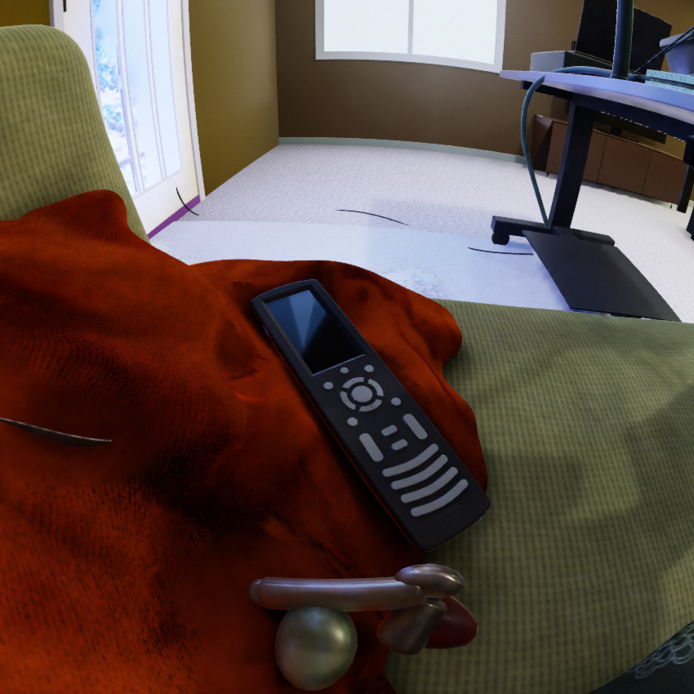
Input: Does the remote @ (345,366) or the small toy @ (313,628) sit farther from the camera?
Output: the remote
Input: Estimate depth: the spot at pixel (82,340). Roughly is fine. Write numbers in words.
Output: thirteen centimetres
Input: Depth comparison between the spot at pixel (524,513) and the spot at pixel (322,600): which is farther?
Output: the spot at pixel (524,513)
Input: Given the spot at pixel (163,320) and the spot at pixel (248,207), return the one closer to the camera.
Output: the spot at pixel (163,320)
